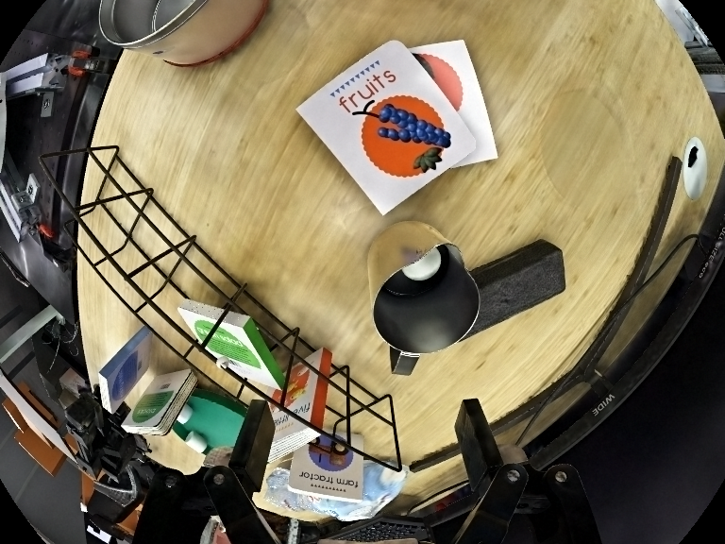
the camera and the surface at <562, 145> more than 9 centimetres apart? Answer yes or no.
Yes.
Is it the surface at <248, 265> or the black wire holder at <224, 359> that's farther from the camera?
The surface at <248, 265>.
Quick one: depth of the cup at <405, 327>? (in cm)
21.4 centimetres.
Can you measure the cup at <405, 327> to the black wire holder at <224, 359>? (in cm)
13.1 centimetres.
Which is closer to the camera if you compare the surface at <256, 169> and the white book at <385, 148>?
The white book at <385, 148>.
